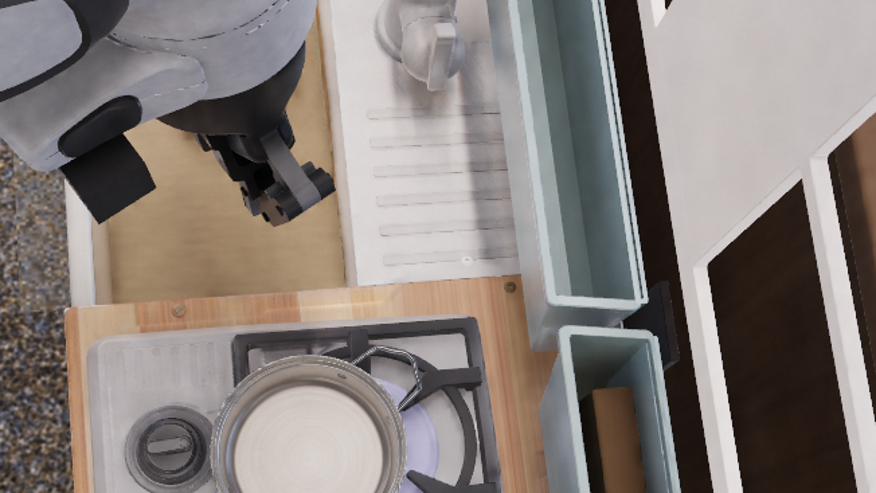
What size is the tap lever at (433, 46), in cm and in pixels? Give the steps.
Actual size ≈ 3.9 cm
Edges: (433, 17), (433, 90)
Size in the image = 90 - 17 = 73 px
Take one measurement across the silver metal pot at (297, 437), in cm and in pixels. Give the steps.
Actual size ≈ 9.9 cm
Edges: (211, 434), (404, 475)
Size in the image = √((404 - 211)² + (475 - 434)²) = 197 px
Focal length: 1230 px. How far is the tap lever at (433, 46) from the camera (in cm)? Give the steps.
Depth = focal length · actual size / size in the image = 1230 · 3.9 / 73 = 65.7 cm
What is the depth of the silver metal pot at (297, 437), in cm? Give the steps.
Depth = focal length · actual size / size in the image = 1230 · 9.9 / 197 = 61.8 cm
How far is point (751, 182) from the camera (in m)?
0.43
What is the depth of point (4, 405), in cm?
117.0
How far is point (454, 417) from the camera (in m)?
0.69
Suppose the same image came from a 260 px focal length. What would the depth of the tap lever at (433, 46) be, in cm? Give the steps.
Depth = focal length · actual size / size in the image = 260 · 3.9 / 73 = 13.9 cm
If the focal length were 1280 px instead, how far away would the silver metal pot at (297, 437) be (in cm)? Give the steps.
Depth = focal length · actual size / size in the image = 1280 · 9.9 / 197 = 64.3 cm
